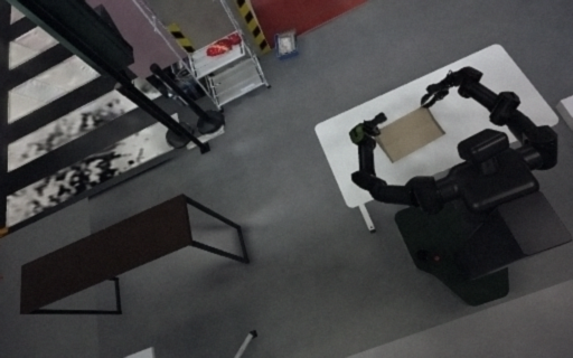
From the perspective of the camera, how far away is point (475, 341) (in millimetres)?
2294

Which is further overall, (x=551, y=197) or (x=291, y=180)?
(x=291, y=180)

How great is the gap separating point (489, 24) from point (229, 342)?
3.389 meters

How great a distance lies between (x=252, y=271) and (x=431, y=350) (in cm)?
140.6

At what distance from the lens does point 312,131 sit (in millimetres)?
3186

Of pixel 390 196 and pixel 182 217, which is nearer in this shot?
pixel 390 196

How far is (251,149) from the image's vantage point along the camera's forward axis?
10.878ft

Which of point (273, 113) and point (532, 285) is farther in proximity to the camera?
point (273, 113)

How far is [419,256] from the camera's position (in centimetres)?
223.4

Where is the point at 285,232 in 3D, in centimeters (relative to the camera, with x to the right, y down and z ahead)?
(-0.5, 43.8, 293.4)

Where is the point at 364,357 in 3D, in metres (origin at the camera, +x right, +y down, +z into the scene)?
(0.535, 1.229, 2.451)

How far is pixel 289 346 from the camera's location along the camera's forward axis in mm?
2621

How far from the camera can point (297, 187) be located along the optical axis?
3.043 metres

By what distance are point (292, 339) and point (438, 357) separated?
3.258 ft

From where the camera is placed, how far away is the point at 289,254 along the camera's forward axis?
9.384ft

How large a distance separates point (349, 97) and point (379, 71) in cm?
36.3

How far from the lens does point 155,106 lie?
275.1 centimetres

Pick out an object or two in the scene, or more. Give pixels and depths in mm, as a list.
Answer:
- snack bag (221, 44): 3168 mm
- rectangular container (293, 36): 3502 mm
- rack (237, 84): 3527 mm
- tan rectangular sheet (411, 126): 2060 mm
